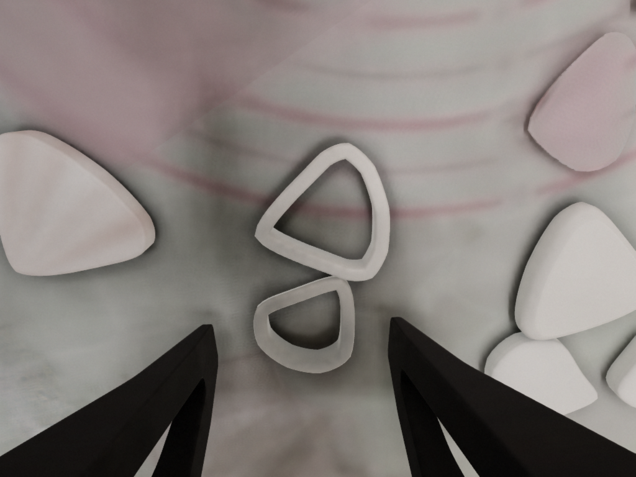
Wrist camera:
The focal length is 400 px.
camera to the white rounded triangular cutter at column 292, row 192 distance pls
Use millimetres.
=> 104 millimetres
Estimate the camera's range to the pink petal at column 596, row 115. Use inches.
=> 4.2 inches
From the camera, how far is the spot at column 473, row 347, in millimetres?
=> 133 millimetres
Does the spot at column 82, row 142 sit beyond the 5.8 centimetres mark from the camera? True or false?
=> true
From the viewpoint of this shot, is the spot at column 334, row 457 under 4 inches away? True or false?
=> false
